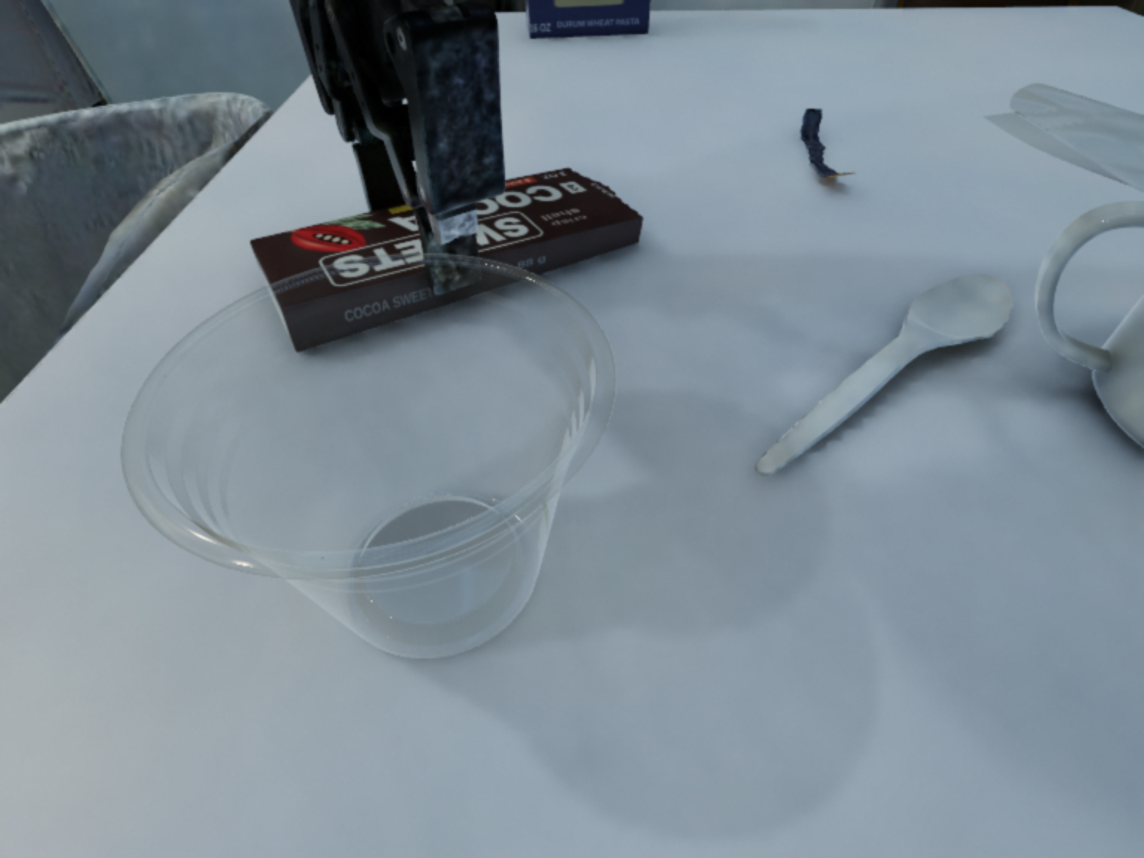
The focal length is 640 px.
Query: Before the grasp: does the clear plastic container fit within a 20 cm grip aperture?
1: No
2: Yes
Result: 2
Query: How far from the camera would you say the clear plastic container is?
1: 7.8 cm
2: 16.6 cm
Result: 2
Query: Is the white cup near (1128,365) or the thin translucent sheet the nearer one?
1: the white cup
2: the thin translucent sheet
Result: 1
